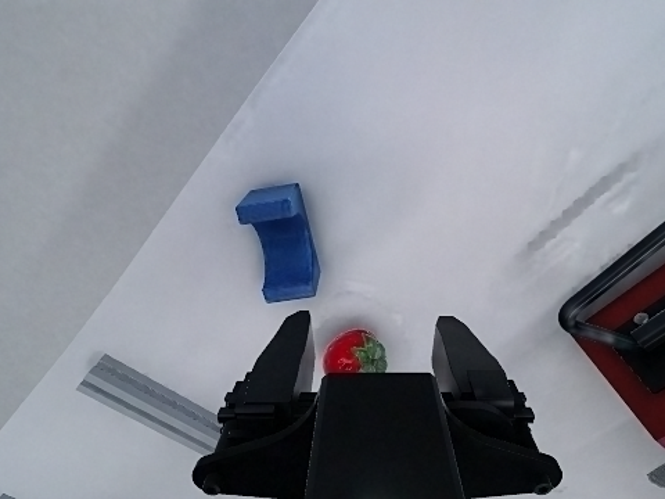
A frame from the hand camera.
**The surface at (32, 495) farther than the surface at (595, 67) by? A rough figure will do.**
It's 18 centimeters deeper.

**Looking at this photo, is the surface at (172, 226) farther from the camera than the surface at (631, 406)? Reply YES or NO.**
YES

**I want to know how far the blue block at (277, 226) is from the camera. A rough figure will do.**
Roughly 23 centimeters from the viewpoint.

**Can you tell how far the surface at (439, 165) is from the camera? A rough figure will do.**
It's 22 centimeters away.

